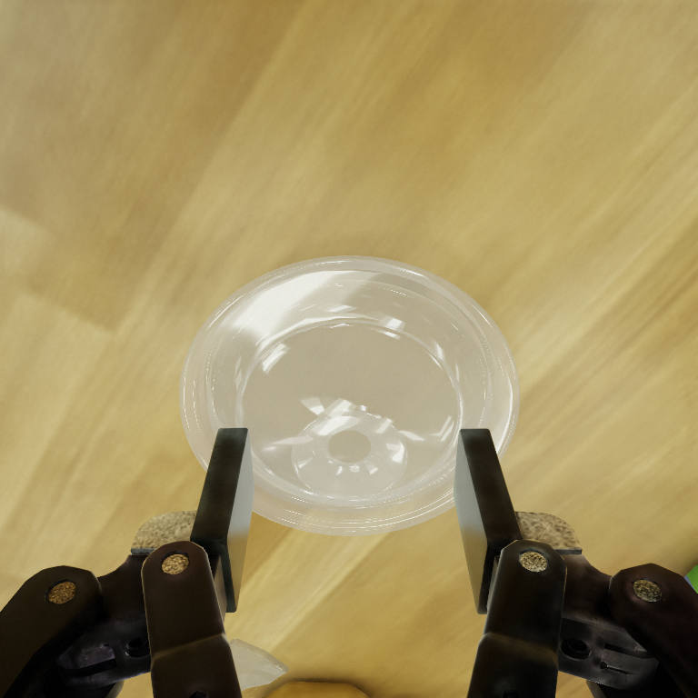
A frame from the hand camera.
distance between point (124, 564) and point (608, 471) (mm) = 150
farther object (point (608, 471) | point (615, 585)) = point (608, 471)
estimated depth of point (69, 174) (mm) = 166
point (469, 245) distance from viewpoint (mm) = 175
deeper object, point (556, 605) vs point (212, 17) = point (212, 17)
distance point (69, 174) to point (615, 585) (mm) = 149
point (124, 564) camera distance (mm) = 130
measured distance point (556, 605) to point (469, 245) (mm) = 93
